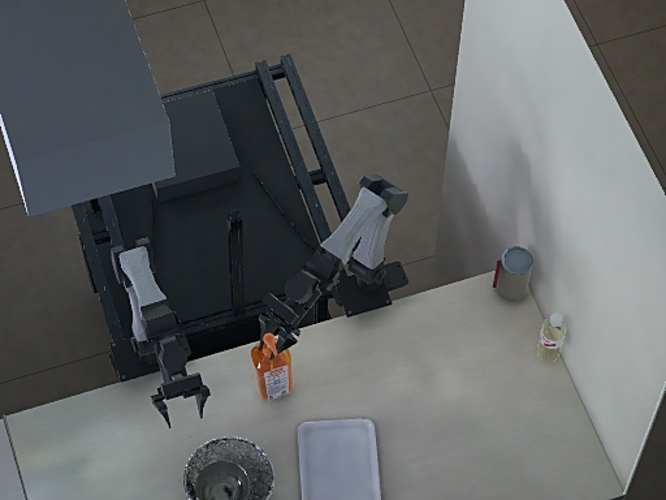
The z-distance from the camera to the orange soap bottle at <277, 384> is 14.8 ft.
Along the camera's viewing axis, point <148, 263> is 14.0 ft out.
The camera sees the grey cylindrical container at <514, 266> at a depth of 15.2 ft.
